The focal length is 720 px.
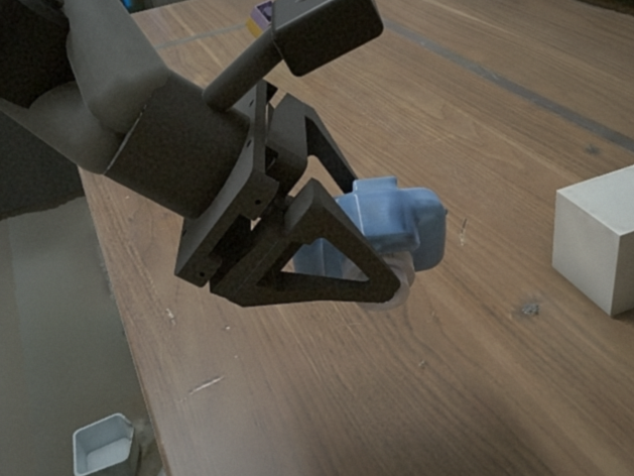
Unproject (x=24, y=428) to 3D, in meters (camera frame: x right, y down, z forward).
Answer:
(-0.676, 0.439, 1.669)

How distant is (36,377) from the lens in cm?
180.7

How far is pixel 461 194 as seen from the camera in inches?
24.84

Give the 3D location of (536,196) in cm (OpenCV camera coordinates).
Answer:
(18.6, -3.5, 61.3)

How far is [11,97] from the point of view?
315 mm

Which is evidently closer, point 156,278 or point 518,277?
point 518,277

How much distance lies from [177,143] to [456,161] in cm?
42.0

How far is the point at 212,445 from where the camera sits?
1.429 ft

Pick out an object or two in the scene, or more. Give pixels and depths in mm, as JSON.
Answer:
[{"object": "plastic tub", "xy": [115, 463], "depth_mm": 1458}, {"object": "white block", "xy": [608, 258], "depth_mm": 464}]

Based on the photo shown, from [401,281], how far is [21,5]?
21.0 cm

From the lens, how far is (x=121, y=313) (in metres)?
0.554

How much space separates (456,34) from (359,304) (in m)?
0.682

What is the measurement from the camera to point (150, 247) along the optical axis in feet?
2.050

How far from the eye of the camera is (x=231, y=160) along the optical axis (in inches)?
12.37

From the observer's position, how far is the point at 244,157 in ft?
1.008

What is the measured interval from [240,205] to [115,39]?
8.7 cm

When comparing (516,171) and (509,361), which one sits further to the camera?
(516,171)

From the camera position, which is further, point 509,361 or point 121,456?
point 121,456
